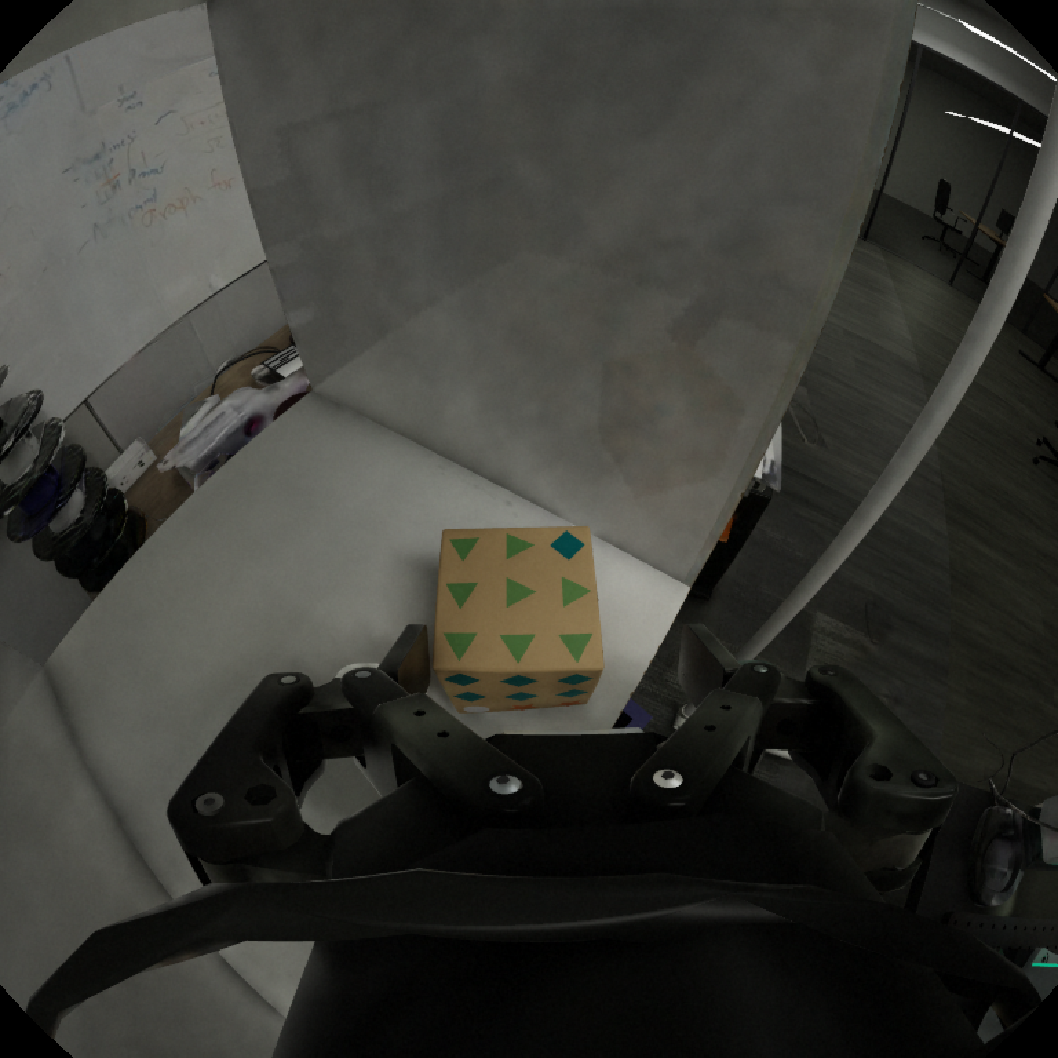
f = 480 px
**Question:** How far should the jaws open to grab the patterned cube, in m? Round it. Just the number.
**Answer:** 0.06

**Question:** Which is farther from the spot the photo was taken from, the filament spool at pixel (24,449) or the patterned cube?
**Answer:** filament spool

